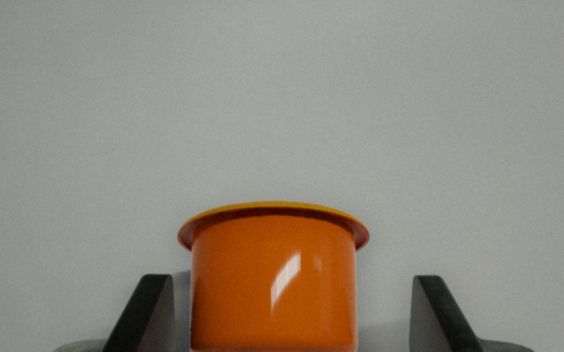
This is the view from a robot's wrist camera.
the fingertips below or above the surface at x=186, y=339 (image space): above
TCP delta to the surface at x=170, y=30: left 4.8 centimetres, up 6.3 centimetres and forward 10.6 centimetres
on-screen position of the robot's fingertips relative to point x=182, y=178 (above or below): below
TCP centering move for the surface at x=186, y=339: left 2.9 centimetres and down 1.8 centimetres
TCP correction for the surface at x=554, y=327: right 7.7 centimetres and down 1.6 centimetres
